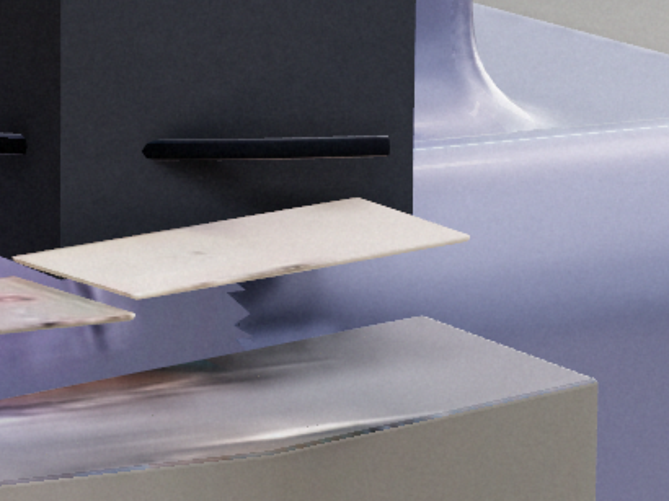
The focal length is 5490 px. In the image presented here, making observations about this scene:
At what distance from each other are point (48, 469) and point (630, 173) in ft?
1.325

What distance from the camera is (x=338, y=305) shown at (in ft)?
6.557

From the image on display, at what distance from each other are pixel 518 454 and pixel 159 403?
12.4 cm

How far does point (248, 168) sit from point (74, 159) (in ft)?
0.226

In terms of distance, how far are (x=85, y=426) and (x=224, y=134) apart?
0.145m

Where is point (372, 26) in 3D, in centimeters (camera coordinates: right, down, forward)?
(1.3, -7.8, 192.0)

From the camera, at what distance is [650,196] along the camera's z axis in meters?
2.076

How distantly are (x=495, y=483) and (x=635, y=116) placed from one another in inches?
16.55

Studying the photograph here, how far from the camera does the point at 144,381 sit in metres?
1.866

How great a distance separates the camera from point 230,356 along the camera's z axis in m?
1.906

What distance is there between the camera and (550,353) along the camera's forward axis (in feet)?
6.712

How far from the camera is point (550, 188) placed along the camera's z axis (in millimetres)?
2057

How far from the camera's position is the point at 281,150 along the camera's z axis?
1.887m

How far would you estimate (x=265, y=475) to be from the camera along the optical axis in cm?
176.8

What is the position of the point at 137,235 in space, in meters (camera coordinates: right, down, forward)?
(-0.067, -0.005, 1.858)

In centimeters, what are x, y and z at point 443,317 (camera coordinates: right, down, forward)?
(4.0, 2.5, 202.0)

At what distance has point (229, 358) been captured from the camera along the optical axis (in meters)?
1.903
